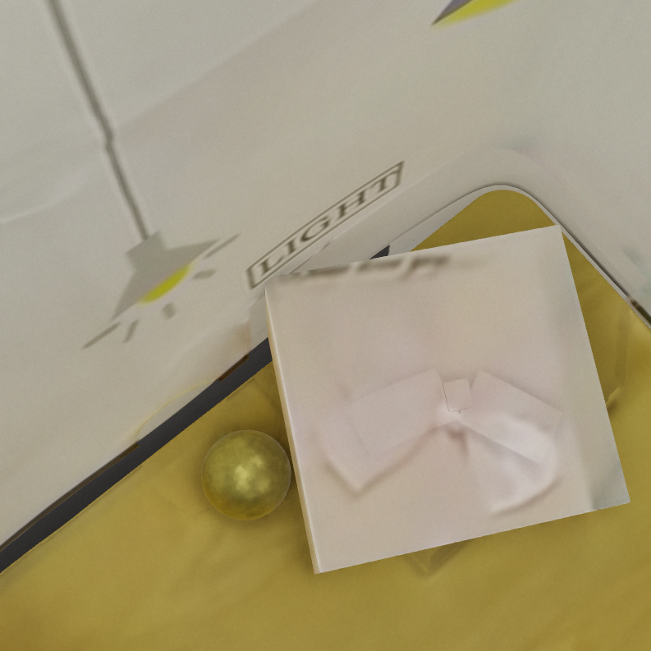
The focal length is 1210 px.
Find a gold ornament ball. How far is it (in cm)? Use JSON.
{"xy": [231, 479], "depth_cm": 64.5}
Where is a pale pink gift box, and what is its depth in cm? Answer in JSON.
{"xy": [504, 420], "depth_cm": 62.7}
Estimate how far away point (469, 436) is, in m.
0.627
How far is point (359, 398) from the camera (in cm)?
62.5
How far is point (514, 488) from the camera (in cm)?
62.3
